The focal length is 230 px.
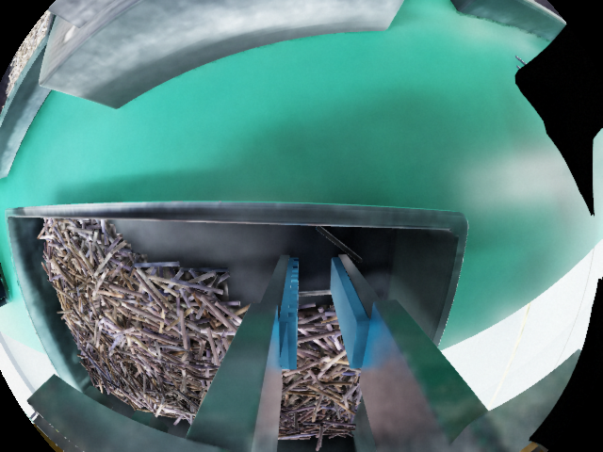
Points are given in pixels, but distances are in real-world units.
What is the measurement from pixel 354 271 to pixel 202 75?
0.357 feet

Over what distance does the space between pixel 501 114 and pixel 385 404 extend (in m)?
0.150

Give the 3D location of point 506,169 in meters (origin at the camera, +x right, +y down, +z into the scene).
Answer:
(0.117, -0.033, 0.092)

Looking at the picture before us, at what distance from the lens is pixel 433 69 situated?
84 mm

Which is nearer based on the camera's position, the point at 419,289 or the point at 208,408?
the point at 208,408

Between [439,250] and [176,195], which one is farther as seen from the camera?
[176,195]

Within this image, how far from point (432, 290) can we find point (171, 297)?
116mm

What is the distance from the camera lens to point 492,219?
97 mm

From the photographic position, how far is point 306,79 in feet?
0.284

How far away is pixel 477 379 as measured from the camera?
107.2 centimetres

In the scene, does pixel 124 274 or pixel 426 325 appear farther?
pixel 124 274

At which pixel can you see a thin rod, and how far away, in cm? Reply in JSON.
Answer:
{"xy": [360, 259], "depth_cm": 9.6}

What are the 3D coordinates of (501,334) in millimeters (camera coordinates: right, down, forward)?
(1335, 725, 998)

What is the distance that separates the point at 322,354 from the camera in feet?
0.344

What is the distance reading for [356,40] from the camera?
0.082 meters

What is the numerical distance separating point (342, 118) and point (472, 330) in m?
0.148

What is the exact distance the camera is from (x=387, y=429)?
0.092ft

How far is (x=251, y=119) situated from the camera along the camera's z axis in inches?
3.54
